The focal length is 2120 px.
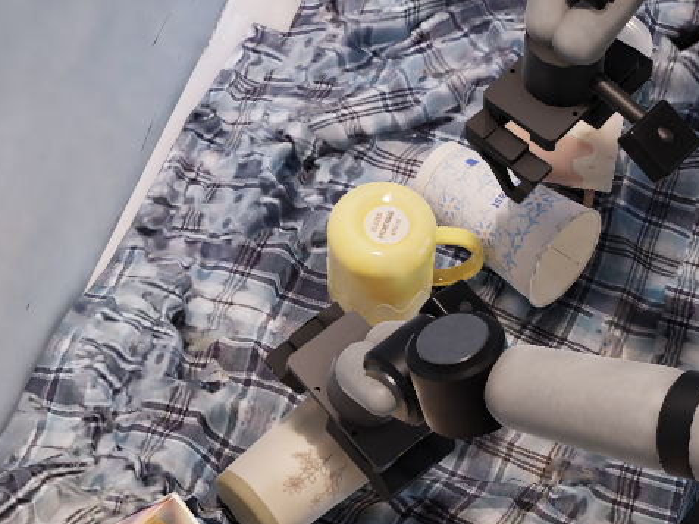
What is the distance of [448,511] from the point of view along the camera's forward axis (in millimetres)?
1571

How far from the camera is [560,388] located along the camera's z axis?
125.3 cm

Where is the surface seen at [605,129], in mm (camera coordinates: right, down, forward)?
(202, -104, 1667)

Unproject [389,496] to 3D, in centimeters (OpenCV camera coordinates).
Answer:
(2.8, 16.3, 146.5)

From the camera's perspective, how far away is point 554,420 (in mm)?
1257

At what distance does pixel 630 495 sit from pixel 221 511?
1.003 ft

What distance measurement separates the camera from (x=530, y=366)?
1.271 metres

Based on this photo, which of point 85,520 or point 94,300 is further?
point 94,300

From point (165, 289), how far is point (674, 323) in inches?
15.76

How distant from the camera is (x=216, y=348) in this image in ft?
5.332

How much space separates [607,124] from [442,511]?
1.107ft

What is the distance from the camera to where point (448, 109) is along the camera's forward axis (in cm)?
177.7

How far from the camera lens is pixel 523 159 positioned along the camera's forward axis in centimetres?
149.1

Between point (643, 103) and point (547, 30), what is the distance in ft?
1.185

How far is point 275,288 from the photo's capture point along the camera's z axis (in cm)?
166.6

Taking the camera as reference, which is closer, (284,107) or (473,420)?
(473,420)

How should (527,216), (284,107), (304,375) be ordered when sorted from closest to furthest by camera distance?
1. (304,375)
2. (527,216)
3. (284,107)

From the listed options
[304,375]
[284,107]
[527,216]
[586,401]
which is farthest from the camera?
[284,107]

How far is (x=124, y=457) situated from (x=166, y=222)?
24.0 centimetres

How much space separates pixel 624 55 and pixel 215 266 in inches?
14.80

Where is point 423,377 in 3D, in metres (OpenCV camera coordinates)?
(0.045, 0.071, 1.292)

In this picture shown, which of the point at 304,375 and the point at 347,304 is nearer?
the point at 304,375

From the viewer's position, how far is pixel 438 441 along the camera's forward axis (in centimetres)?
149.4
